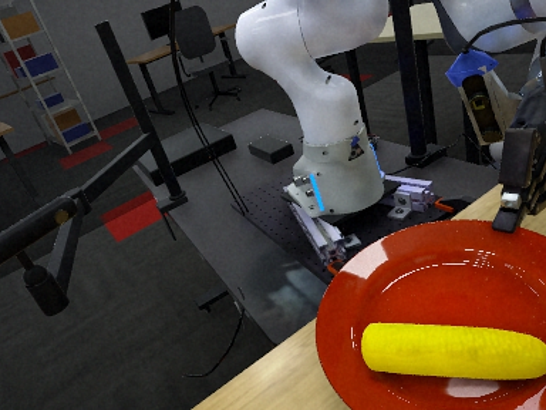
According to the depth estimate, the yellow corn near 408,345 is 370 mm from the camera.
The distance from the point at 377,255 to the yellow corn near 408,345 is 147 mm.
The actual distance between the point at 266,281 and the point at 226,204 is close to 374 mm.
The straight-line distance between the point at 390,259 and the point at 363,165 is 322 mm.
